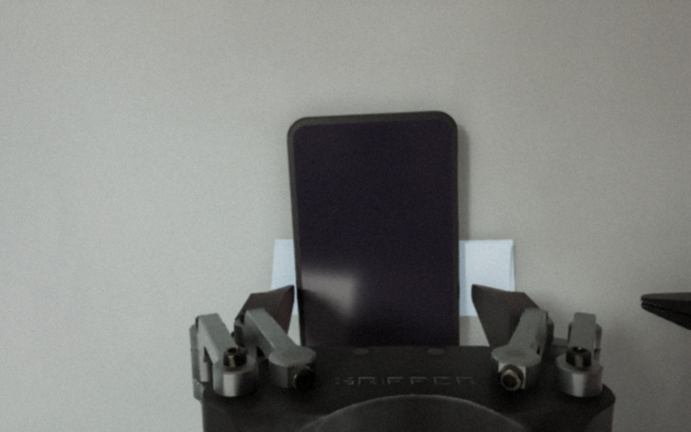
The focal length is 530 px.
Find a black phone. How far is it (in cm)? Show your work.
Position in the image: (346, 244)
Edge pixels: (292, 231), (458, 227)
Apparent size = sqrt((458 - 292)**2 + (231 - 227)**2) = 166 px
Actual size ~ 6.9 cm
Depth = focal length * actual size / apparent size = 530 * 6.9 / 166 = 22.0 cm
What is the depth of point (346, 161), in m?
0.215
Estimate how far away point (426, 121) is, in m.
0.211
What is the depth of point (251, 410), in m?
0.112
